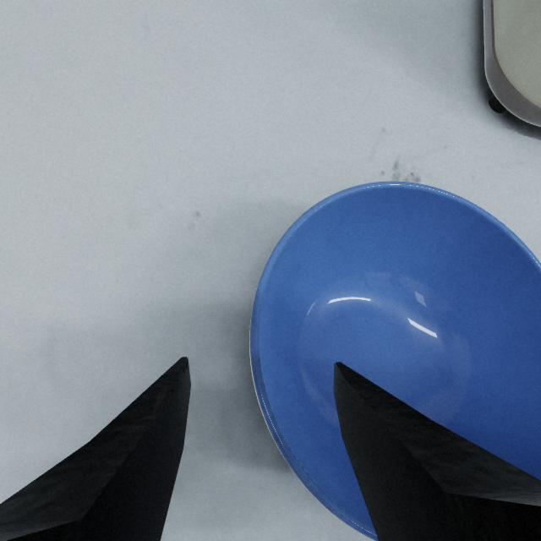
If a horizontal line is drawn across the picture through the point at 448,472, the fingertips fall above it.
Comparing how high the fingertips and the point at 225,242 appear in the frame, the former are lower.
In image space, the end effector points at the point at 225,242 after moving up.
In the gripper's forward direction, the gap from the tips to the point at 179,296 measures 79 mm.
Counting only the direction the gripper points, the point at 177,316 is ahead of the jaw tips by 72 mm.
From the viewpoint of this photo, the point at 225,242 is 207 mm away.
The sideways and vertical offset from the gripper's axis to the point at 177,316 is 37 mm to the left and 15 mm down.
